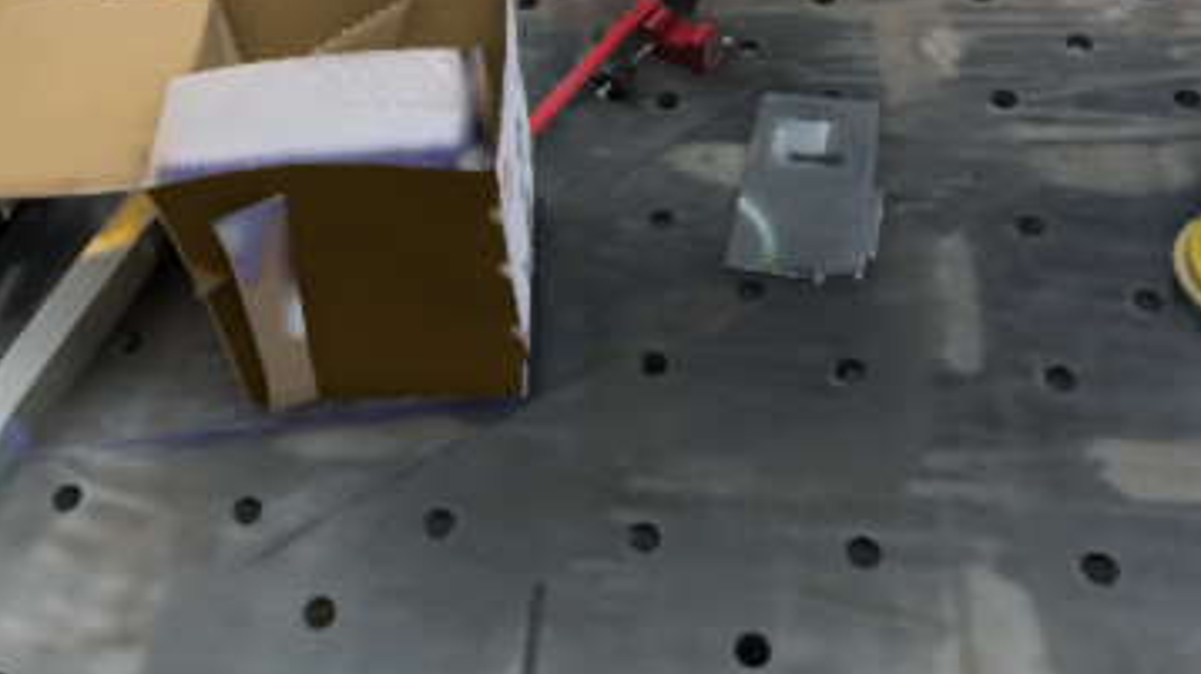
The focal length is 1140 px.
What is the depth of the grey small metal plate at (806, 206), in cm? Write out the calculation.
Physical size ≈ 7.7 cm
Opposite edges: (744, 178), (882, 197)
Apparent size = √((882 − 744)² + (197 − 178)²) = 139 px
Depth = focal length × physical size ÷ apparent size = 1140 × 7.7 ÷ 139 = 63.2 cm
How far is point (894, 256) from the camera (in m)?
0.626
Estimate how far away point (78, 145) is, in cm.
51.1
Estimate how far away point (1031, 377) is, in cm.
56.9
